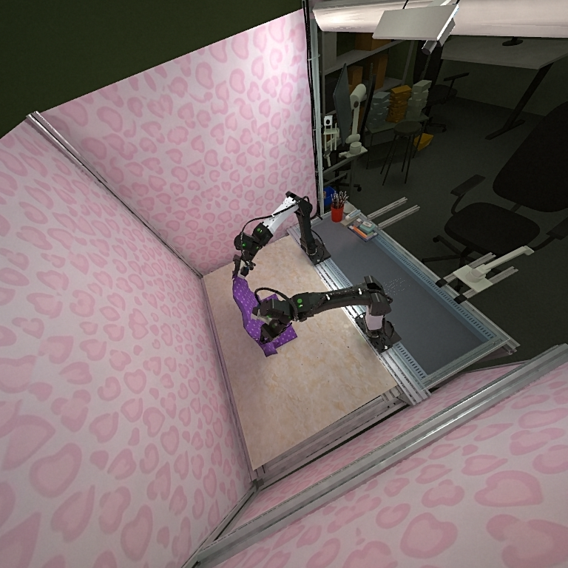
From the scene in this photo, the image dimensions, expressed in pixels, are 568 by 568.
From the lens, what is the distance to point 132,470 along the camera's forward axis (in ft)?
1.393

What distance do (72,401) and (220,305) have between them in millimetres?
843

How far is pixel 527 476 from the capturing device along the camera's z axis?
0.784 ft

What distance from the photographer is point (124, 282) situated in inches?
27.11

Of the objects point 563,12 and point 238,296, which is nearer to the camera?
point 563,12

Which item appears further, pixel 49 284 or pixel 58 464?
pixel 49 284

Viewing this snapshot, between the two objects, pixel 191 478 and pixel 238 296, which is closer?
pixel 191 478

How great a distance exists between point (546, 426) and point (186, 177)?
133.8 cm

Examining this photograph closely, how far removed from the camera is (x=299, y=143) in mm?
1051

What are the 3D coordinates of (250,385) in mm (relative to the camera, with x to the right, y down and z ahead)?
(-167, 504, 945)

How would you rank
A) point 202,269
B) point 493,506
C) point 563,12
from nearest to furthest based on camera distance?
1. point 493,506
2. point 563,12
3. point 202,269

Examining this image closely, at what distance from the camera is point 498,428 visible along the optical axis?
36.2cm

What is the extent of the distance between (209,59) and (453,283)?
227.4cm

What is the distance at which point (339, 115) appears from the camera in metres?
0.923

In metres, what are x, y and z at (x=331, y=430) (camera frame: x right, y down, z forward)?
(0.203, 0.622, 0.812)

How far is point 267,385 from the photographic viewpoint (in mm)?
930

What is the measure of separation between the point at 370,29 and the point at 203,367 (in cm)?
132.1

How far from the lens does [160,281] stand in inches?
35.55

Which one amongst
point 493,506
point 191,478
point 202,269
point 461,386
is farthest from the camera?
point 202,269

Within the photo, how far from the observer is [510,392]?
452 mm

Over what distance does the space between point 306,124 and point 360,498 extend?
1.407 metres

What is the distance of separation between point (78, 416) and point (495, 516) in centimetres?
67.5

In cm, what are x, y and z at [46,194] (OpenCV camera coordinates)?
(-70.4, -26.6, 56.5)
